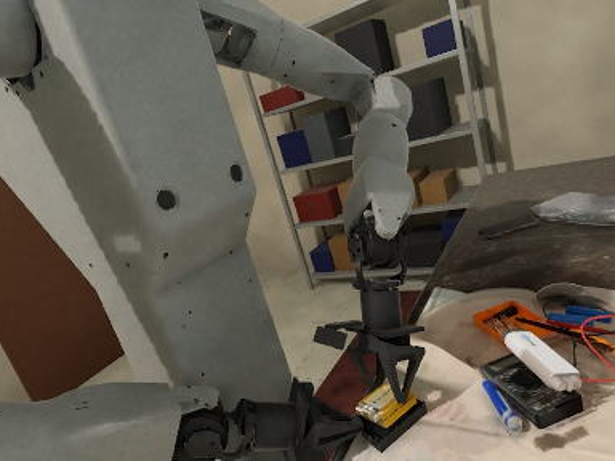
Prompt: What's the front-to-back distance from the blue screwdriver at x=513, y=418 to pixel x=526, y=343, relative to the camera? A rough figure will do. Use a full sentence.
Response: Relative to the camera, pixel x=526, y=343 is deeper than the blue screwdriver at x=513, y=418 by 0.08 meters.

Prompt: What's the front-to-back distance from pixel x=34, y=181 to pixel x=269, y=12, relative to the camera? A rough figure will do. Use a full sentence.
Response: Relative to the camera, pixel x=269, y=12 is deeper than pixel x=34, y=181 by 0.14 meters.

Prompt: What's the front-to-back distance from pixel x=154, y=125 to the yellow battery pack at x=373, y=404, relative to the camera? A rough figure will do. Use a full sentence.
Response: Relative to the camera, the yellow battery pack at x=373, y=404 is deeper than pixel x=154, y=125 by 0.10 meters.

